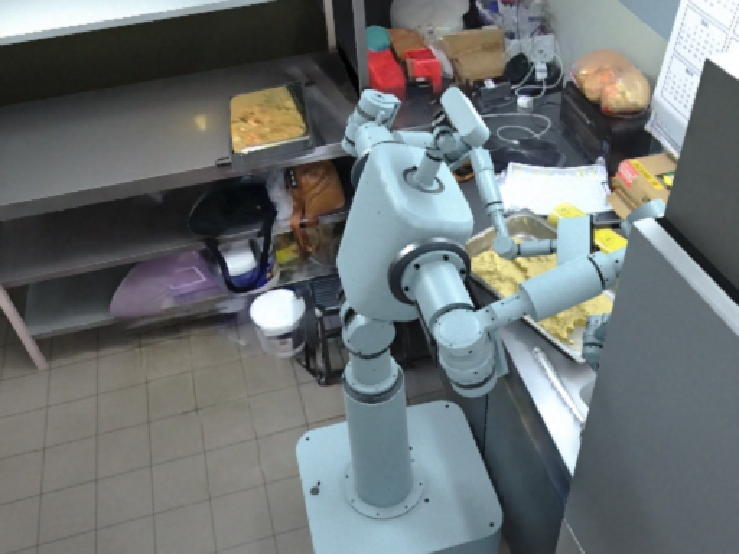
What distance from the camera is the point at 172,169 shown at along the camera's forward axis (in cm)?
265.9

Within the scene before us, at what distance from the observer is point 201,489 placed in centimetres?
268.0

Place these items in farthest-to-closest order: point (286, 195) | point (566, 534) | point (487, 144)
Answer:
point (286, 195) > point (487, 144) > point (566, 534)

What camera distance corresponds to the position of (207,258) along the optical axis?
119.24 inches

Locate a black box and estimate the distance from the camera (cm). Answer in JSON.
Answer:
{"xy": [605, 140], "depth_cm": 237.6}

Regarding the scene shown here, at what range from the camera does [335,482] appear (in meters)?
2.268

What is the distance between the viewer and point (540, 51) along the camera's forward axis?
2938mm

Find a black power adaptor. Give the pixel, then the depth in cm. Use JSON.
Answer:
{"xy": [494, 95], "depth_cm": 280.3}

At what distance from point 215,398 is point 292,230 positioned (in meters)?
0.745

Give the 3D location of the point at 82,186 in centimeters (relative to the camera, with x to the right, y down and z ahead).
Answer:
(-101.4, -31.9, 261.9)

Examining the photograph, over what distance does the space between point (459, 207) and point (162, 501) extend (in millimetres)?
1771

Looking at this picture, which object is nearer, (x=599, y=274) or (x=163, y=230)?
(x=599, y=274)

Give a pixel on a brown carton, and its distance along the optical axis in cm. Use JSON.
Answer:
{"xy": [481, 55], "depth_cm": 294.0}

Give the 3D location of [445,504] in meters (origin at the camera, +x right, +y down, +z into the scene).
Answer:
(0.224, 0.673, 2.190)

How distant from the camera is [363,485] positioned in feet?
7.025

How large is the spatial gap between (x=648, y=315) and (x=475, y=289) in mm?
1128

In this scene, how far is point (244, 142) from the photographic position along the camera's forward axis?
2646 millimetres

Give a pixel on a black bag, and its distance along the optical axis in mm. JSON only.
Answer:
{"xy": [237, 209], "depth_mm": 2866}

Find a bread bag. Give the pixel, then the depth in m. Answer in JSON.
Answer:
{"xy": [601, 65], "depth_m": 2.458}

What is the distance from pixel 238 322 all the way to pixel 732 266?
2.588 m

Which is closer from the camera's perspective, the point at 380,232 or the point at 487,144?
the point at 380,232

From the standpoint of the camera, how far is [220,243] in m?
2.938
